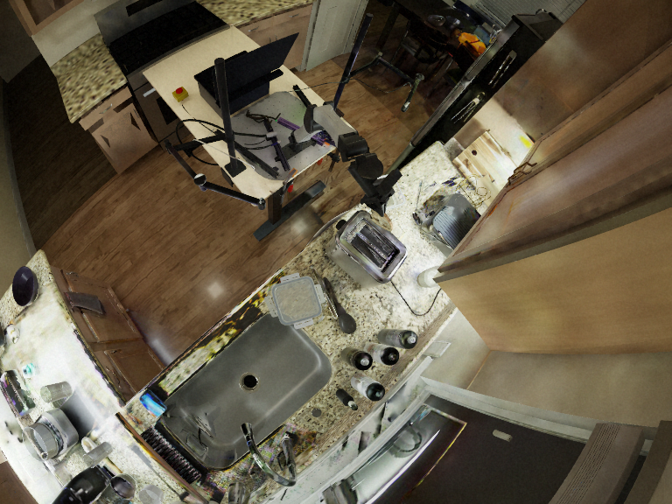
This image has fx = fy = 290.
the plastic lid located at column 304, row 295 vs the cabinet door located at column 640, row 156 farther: The plastic lid
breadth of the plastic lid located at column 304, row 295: 8.4 inches
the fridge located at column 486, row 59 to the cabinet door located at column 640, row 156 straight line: 40.4 inches
